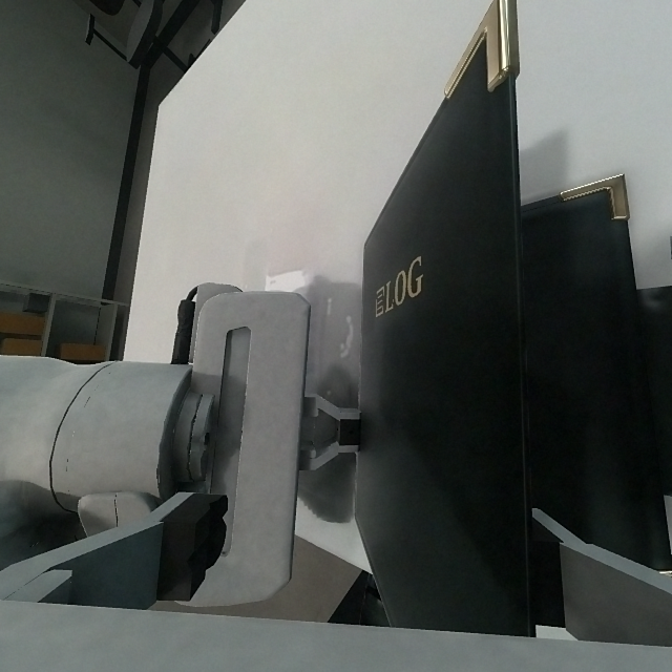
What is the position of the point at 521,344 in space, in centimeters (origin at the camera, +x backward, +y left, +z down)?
(-6.0, -4.5, 0.2)

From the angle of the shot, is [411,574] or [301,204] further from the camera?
[301,204]

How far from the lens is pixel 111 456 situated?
123mm

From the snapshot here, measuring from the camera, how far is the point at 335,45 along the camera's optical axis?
289 mm

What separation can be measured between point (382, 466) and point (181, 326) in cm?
15.8

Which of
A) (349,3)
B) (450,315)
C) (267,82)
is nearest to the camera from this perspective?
(450,315)

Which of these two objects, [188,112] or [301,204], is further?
[188,112]

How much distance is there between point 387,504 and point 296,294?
13.8 cm

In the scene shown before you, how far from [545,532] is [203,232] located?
487 mm

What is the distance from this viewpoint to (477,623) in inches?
2.57

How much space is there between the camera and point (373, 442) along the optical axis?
158 mm

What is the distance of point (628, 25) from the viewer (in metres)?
0.150

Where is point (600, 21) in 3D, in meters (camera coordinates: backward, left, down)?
(-0.158, -0.169, -0.201)

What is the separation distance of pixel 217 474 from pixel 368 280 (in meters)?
0.171

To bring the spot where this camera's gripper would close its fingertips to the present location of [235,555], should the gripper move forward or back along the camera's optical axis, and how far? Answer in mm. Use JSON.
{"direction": "forward", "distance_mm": 76}

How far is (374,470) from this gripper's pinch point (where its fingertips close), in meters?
0.081

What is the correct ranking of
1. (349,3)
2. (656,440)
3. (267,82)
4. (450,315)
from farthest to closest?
(267,82), (349,3), (656,440), (450,315)

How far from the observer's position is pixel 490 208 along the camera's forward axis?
0.071 m

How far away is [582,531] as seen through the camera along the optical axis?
131 mm

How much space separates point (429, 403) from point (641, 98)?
22.1cm

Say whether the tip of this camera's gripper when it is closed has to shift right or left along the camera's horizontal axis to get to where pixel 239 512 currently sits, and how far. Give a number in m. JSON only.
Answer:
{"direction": "left", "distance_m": 0.066}

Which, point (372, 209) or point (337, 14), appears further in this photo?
point (337, 14)

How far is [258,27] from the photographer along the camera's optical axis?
15.33 inches

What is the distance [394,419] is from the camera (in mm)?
127

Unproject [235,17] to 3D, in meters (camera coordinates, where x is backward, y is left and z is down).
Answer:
(-0.438, 0.178, -0.565)

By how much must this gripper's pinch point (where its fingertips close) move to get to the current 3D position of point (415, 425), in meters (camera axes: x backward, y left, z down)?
(-0.027, -0.029, -0.020)

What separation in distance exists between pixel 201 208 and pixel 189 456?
42.2 cm
